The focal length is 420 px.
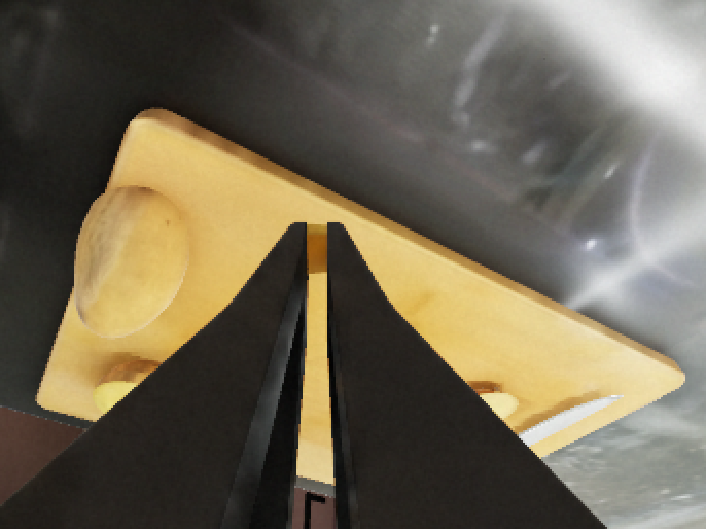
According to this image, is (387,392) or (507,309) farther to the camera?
(507,309)

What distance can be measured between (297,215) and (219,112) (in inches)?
2.06

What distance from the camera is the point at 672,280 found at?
22.7 cm

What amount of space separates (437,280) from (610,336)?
0.11 meters

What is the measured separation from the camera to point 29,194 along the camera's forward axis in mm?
173

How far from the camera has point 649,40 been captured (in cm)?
13.9

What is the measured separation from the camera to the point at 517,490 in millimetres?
33

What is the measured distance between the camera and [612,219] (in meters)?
0.20

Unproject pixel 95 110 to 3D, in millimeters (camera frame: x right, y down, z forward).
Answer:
(-101, -62, 146)

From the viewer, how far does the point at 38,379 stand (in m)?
0.28

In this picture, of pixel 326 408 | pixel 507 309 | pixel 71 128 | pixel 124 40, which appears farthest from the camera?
pixel 326 408

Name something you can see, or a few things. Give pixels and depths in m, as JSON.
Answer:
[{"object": "knife", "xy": [597, 404], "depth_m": 0.277}, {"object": "light brown whole potato", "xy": [124, 248], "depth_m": 0.153}]

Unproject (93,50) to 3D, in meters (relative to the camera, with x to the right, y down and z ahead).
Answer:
(-0.094, -0.077, 0.130)

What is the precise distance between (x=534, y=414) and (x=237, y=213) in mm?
234

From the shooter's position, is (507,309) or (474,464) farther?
(507,309)

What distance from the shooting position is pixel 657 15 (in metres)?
0.13

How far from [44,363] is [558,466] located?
38.3 centimetres

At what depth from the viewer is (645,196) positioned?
0.19 m
